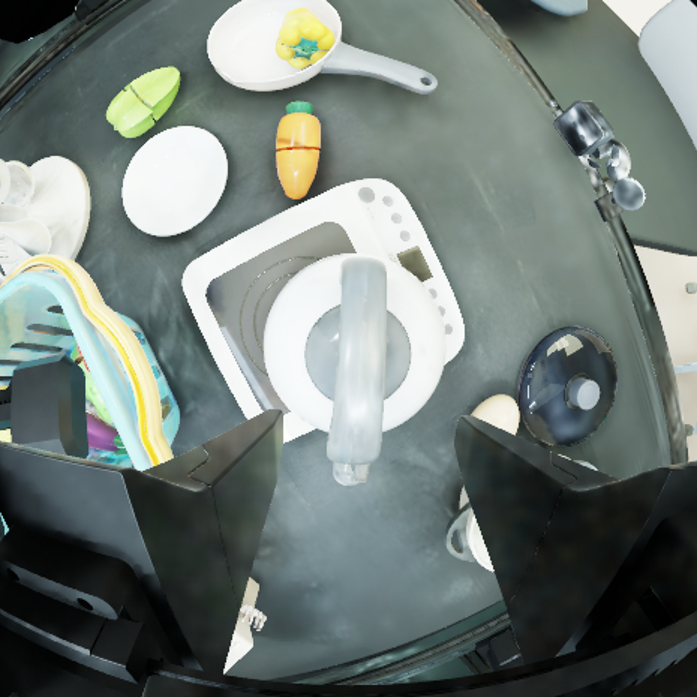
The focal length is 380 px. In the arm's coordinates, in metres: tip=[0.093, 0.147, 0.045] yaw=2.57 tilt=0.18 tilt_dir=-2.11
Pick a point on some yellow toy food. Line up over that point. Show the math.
Yellow toy food: at (293, 30)
Spot straight below the gripper: (363, 398)
Gap right in the picture ≈ -0.061 m
Gap up in the picture ≈ 0.261 m
Picture right, in the arm's axes = (cos(yaw), sin(yaw)) = (cos(2.57), sin(2.57)) = (-0.841, 0.541)
Picture up, in the arm's axes = (-sin(yaw), cos(yaw)) = (-0.541, -0.841)
Move = gap right × picture right + gap up × picture up = -0.061 × (-0.841, 0.541) + 0.261 × (-0.541, -0.841) = (-0.090, -0.253) m
Target = tip + move = (0.093, 0.147) + (-0.090, -0.253) = (0.003, -0.106) m
Distance to move = √((-0.090)² + (-0.253)²) = 0.269 m
Lined up to begin with (within 0.02 m)? 0.269 ≥ 0.02, so no
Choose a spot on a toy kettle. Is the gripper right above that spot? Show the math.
Toy kettle: at (360, 317)
Spot straight below the gripper: (363, 398)
Gap right in the picture ≈ -0.003 m
Gap up in the picture ≈ 0.032 m
Picture right, in the arm's axes = (cos(yaw), sin(yaw)) = (cos(2.57), sin(2.57)) = (-0.841, 0.541)
Picture up, in the arm's axes = (-sin(yaw), cos(yaw)) = (-0.541, -0.841)
Move = gap right × picture right + gap up × picture up = -0.003 × (-0.841, 0.541) + 0.032 × (-0.541, -0.841) = (-0.015, -0.029) m
Target = tip + move = (0.093, 0.147) + (-0.015, -0.029) = (0.078, 0.118) m
Distance to move = √((-0.015)² + (-0.029)²) = 0.033 m
Lined up (within 0.02 m)? 0.033 ≥ 0.02, so no
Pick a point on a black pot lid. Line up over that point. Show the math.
Black pot lid: at (553, 387)
Spot straight below the gripper: (363, 398)
Gap right in the picture ≈ 0.178 m
Gap up in the picture ≈ -0.021 m, after correcting for the viewing angle (in raw pixels, the point is above the landing spot)
Picture right, in the arm's axes = (cos(yaw), sin(yaw)) = (cos(2.57), sin(2.57)) = (-0.841, 0.541)
Picture up, in the arm's axes = (-sin(yaw), cos(yaw)) = (-0.541, -0.841)
Move = gap right × picture right + gap up × picture up = 0.178 × (-0.841, 0.541) + (-0.021) × (-0.541, -0.841) = (-0.138, 0.114) m
Target = tip + move = (0.093, 0.147) + (-0.138, 0.114) = (-0.045, 0.261) m
Distance to move = √((-0.138)² + 0.114²) = 0.179 m
Lined up to begin with (within 0.02 m)? 0.179 ≥ 0.02, so no
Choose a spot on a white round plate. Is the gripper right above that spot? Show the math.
White round plate: at (192, 182)
Spot straight below the gripper: (363, 398)
Gap right in the picture ≈ -0.142 m
Gap up in the picture ≈ 0.140 m
Picture right, in the arm's axes = (cos(yaw), sin(yaw)) = (cos(2.57), sin(2.57)) = (-0.841, 0.541)
Picture up, in the arm's axes = (-sin(yaw), cos(yaw)) = (-0.541, -0.841)
Move = gap right × picture right + gap up × picture up = -0.142 × (-0.841, 0.541) + 0.140 × (-0.541, -0.841) = (0.044, -0.195) m
Target = tip + move = (0.093, 0.147) + (0.044, -0.195) = (0.137, -0.048) m
Distance to move = √(0.044² + (-0.195)²) = 0.200 m
Lined up (within 0.02 m)? 0.200 ≥ 0.02, so no
